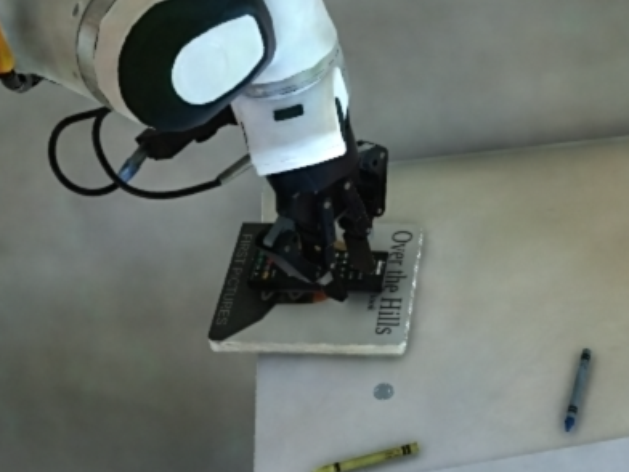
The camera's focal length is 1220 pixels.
How far into the scene is the spot at 448,341, counting from the camera, in centimetres? A rough figure will do.
=> 109 centimetres
Depth of the spot at 230,8 from the viewer, in centimetres? A rough figure will do.
=> 77 centimetres
What's nearer the camera in this picture, the spot at 288,464 or the spot at 58,143?
=> The spot at 288,464
Need depth of the spot at 623,222 from the camera. Give it in centimetres. A rough figure will do.
=> 117 centimetres
What's the range from the camera to the spot at 376,442, in centimetres? A rough figure will do.
=> 102 centimetres
is the spot at 305,331 further away than 45 centimetres from cam
=> Yes
how far is it the spot at 376,442 to the spot at 623,222
Give it in centimetres. A rough figure will do.
=> 35 centimetres
